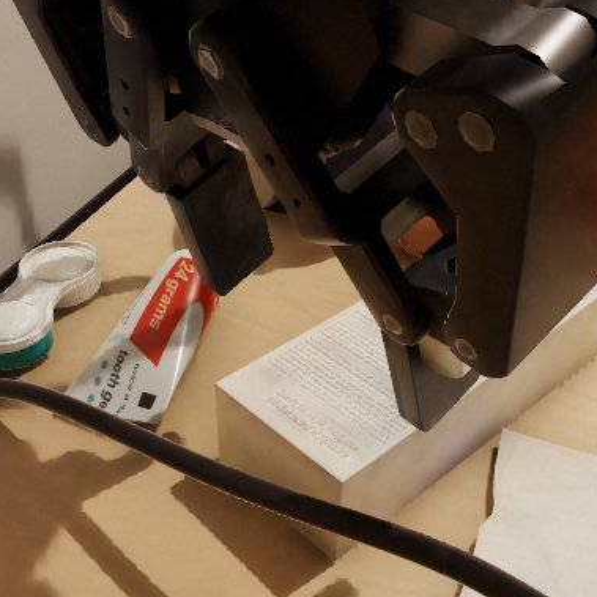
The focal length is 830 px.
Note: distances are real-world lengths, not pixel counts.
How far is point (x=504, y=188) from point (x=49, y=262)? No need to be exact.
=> 0.24m
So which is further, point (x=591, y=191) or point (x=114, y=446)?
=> Point (x=114, y=446)
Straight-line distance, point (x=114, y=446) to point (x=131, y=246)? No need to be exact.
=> 0.12m
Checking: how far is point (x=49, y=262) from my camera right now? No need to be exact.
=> 0.31m
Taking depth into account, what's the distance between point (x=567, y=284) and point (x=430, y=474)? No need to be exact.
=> 0.12m
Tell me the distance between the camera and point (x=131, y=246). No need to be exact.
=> 0.35m
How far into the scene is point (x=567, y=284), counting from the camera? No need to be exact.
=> 0.14m
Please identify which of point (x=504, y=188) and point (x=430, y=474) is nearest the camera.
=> Point (x=504, y=188)
